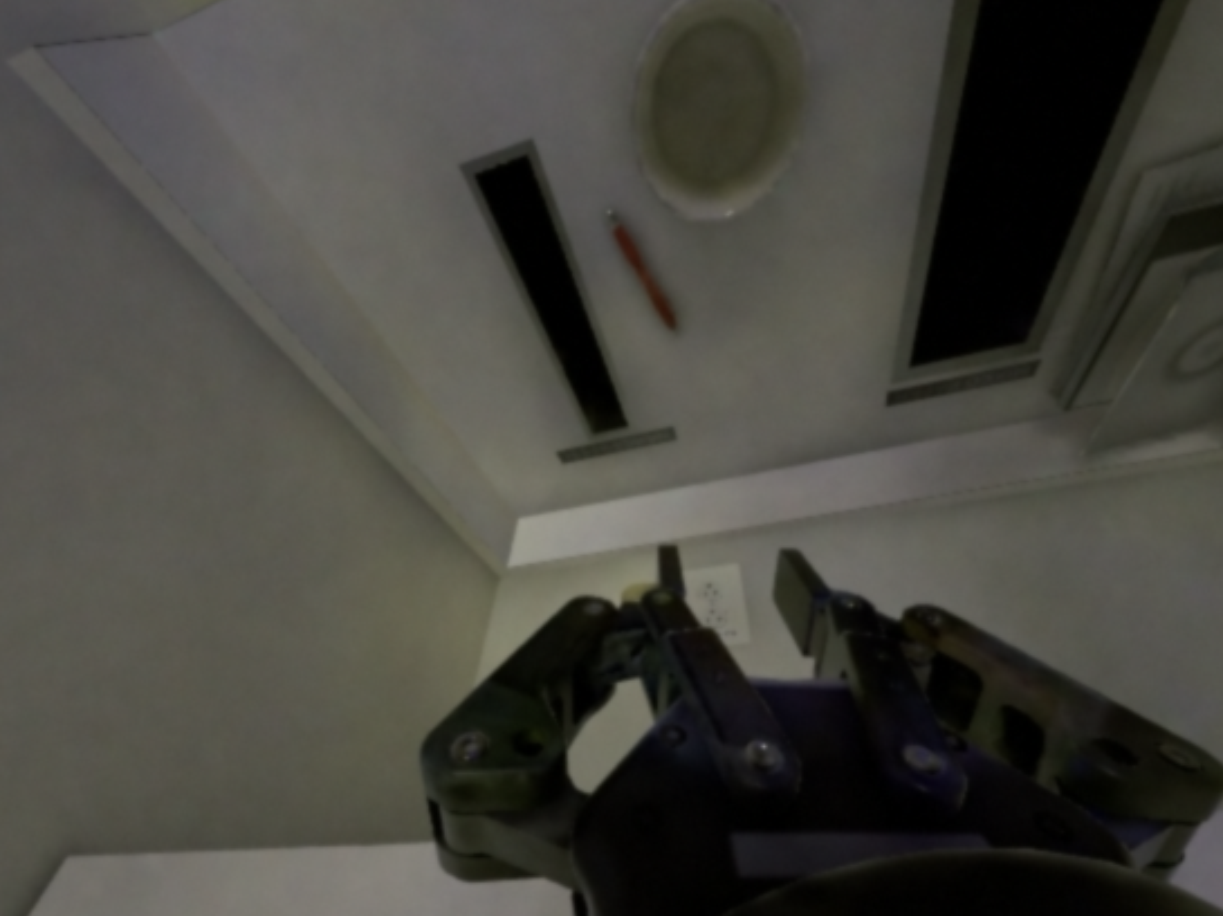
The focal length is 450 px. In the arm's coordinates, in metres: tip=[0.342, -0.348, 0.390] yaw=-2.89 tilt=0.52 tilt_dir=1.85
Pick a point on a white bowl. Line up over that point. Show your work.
White bowl: pixel (699, 156)
Spot straight below the gripper: (675, 216)
Error right in the image ≈ 0.015 m
Error up in the image ≈ 0.048 m
Image right, in the arm's axes = (cos(yaw), sin(yaw)) = (cos(-2.89), sin(-2.89)) = (-0.969, -0.249)
Image up, in the arm's axes = (-sin(yaw), cos(yaw)) = (0.249, -0.969)
Move = error right × image right + error up × image up = 0.015 × (-0.969, -0.249) + 0.048 × (0.249, -0.969) = (-0.003, -0.050) m
New position = tip + move = (0.342, -0.348) + (-0.003, -0.050) = (0.339, -0.398) m
Distance to move = √((-0.003)² + (-0.050)²) = 0.050 m
Lined up already (within 0.02 m)? 0.050 ≥ 0.02, so no
